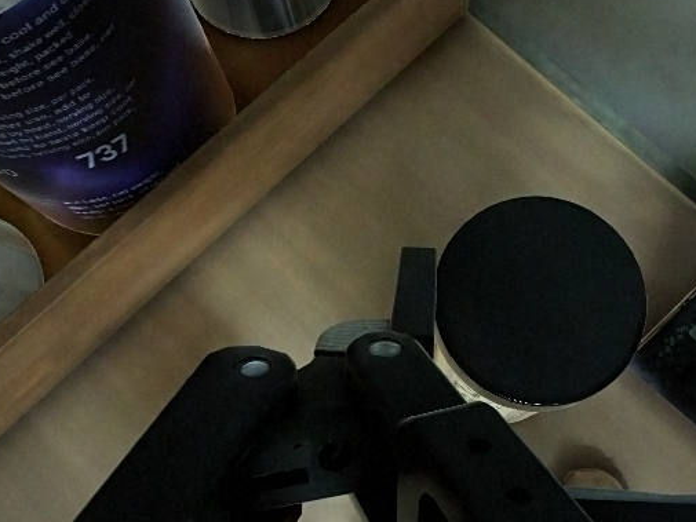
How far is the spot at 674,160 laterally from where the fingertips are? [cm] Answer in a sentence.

The side-to-side move that centers the gripper on the spot at 674,160 is 6.3 cm to the right.

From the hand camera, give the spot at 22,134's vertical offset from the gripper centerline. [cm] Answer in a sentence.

To line the gripper up with the spot at 22,134 in its own frame, it must move 1.9 cm up.

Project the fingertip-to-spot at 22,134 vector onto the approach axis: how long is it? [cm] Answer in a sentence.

The fingertips would draw even with the spot at 22,134 after a forward move of 4.5 cm.

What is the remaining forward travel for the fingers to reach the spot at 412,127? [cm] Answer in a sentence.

For the fingertips to be even with the spot at 412,127, the arm must advance 15.5 cm.

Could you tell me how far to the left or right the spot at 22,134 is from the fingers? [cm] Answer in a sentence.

The sideways correction needed to align the end effector with the spot at 22,134 is 13.4 cm to the left.

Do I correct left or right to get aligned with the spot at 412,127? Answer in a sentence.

The side of the gripper that the spot at 412,127 is on is the left.

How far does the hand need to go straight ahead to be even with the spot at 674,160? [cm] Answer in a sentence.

In the gripper's forward direction, the gap from the tips to the spot at 674,160 measures 15.3 cm.

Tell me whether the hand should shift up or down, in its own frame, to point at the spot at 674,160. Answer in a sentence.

For pointing at the spot at 674,160, the required vertical shift in the gripper frame is down.

